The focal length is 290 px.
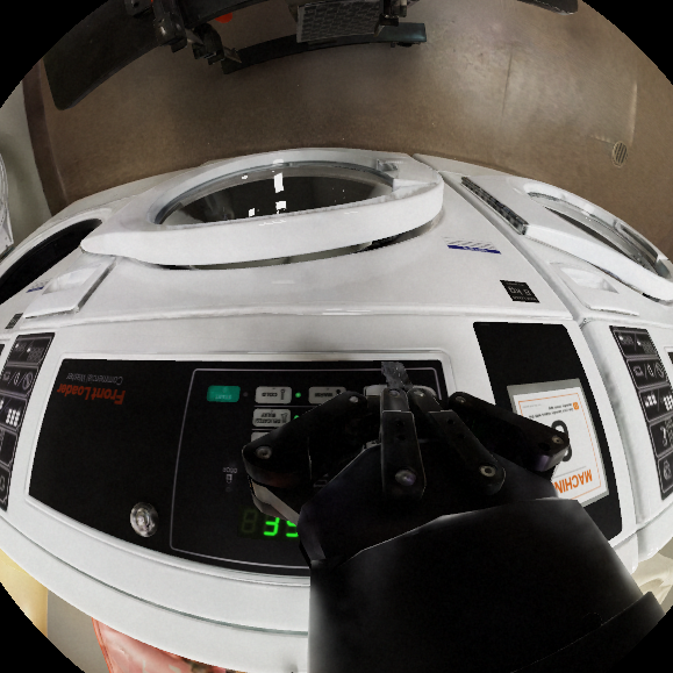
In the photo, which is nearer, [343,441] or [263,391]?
[343,441]

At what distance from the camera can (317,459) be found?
0.108 metres

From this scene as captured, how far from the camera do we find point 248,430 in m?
0.163

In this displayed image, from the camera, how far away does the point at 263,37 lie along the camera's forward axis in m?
0.537

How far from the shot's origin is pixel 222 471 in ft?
0.486

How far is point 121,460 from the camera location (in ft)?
0.476

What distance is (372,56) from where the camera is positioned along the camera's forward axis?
0.598m

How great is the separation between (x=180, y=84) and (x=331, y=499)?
1190 millimetres

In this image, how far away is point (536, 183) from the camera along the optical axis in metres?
0.555

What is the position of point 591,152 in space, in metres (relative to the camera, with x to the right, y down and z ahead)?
(1.083, -0.809, 0.709)

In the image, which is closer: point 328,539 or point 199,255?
point 328,539

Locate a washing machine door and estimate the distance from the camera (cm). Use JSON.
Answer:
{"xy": [238, 203], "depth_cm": 55.9}

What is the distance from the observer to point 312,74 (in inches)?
25.52

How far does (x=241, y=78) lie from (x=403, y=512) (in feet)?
3.633

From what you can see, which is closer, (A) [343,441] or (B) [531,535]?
(B) [531,535]

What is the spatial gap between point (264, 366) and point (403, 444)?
127 mm

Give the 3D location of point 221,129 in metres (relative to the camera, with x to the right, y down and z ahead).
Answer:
(-0.401, -0.715, 0.764)

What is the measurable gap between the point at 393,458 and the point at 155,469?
15.7 cm
